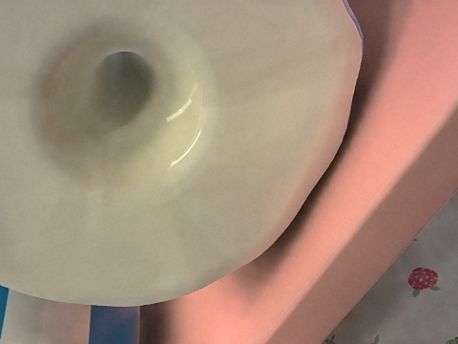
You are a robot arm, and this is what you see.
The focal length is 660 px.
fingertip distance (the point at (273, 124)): 2.4 inches
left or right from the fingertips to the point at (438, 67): Right
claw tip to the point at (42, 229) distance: 2.4 inches
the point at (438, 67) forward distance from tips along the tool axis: 1.9 inches
